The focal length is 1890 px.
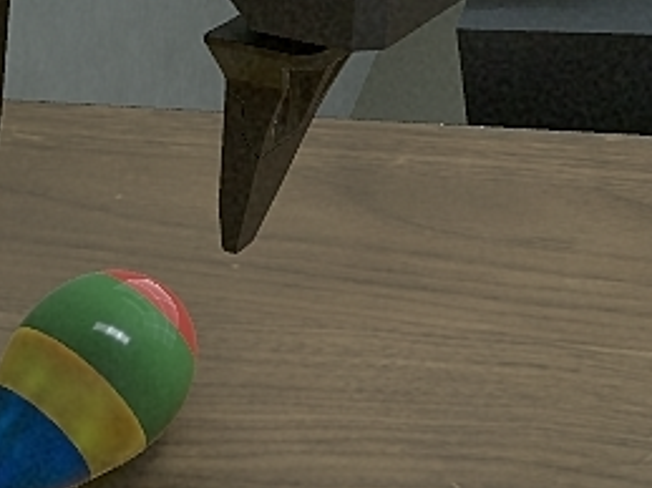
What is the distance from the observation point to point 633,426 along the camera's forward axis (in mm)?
590

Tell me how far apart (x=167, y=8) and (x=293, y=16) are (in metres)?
1.204

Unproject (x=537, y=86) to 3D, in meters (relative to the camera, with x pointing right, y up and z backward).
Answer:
(0.085, 0.064, -0.773)

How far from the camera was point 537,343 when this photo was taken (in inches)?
24.50

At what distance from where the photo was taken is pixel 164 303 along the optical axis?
59.0cm

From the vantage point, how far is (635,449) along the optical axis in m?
0.583

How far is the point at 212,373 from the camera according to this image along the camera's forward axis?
63.2 cm

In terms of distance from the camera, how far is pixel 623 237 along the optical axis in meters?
0.654

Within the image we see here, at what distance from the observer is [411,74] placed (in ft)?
7.210

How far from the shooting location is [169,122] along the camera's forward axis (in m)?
0.740

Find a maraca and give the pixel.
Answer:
(132, 373)

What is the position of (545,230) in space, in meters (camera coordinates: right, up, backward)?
(0.076, 0.005, -0.663)
